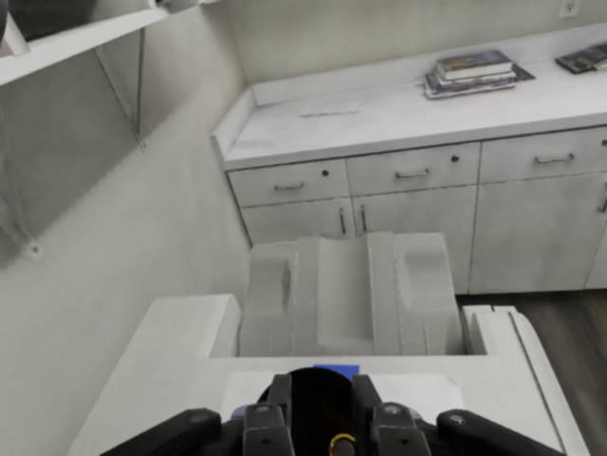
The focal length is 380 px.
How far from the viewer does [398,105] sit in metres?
1.500

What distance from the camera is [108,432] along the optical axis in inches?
18.15

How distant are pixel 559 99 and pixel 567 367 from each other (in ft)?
3.178

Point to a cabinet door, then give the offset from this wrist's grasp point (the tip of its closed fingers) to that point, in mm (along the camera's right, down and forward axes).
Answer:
(523, 239), offset (832, -29, 1282)

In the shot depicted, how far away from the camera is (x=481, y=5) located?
1.513 m

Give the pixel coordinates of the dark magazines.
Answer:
(583, 60)

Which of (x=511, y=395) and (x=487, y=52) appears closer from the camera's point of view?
(x=511, y=395)

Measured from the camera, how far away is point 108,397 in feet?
1.644

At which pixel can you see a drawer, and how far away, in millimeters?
[414,166], 1320 millimeters

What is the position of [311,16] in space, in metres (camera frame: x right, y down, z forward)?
(0.034, -0.897, 1.609)

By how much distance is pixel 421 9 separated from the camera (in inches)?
60.91

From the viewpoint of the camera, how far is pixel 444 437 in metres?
0.111

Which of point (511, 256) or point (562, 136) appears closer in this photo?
point (562, 136)

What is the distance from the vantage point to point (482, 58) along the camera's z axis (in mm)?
1515

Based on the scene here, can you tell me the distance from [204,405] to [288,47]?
5.248ft

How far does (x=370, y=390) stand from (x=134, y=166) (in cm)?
91.5

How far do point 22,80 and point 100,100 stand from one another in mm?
185

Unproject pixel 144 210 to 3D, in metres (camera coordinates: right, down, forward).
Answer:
(-0.397, -0.044, 0.946)

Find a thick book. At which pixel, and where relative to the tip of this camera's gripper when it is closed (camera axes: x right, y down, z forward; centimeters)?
[450, 70], offset (56.3, -68.5, 130.8)

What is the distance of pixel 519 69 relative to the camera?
1.547 m

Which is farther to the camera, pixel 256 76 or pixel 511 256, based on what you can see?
pixel 256 76
